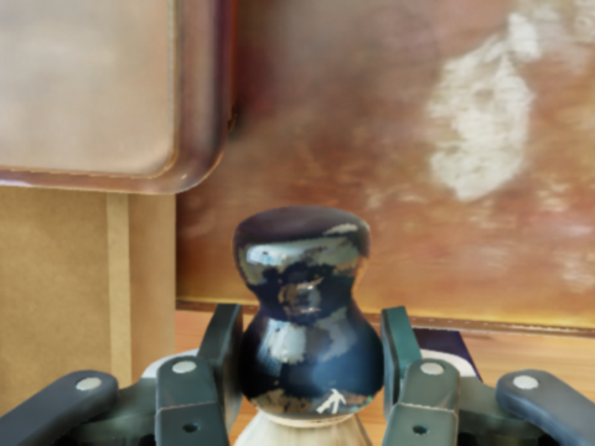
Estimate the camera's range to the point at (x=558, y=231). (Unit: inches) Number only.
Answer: 13
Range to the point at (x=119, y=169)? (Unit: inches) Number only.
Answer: 8
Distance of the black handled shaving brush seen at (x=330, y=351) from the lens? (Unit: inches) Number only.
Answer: 6
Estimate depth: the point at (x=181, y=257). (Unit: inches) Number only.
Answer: 13
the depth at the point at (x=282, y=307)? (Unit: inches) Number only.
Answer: 6
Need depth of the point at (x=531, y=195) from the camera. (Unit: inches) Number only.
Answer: 13
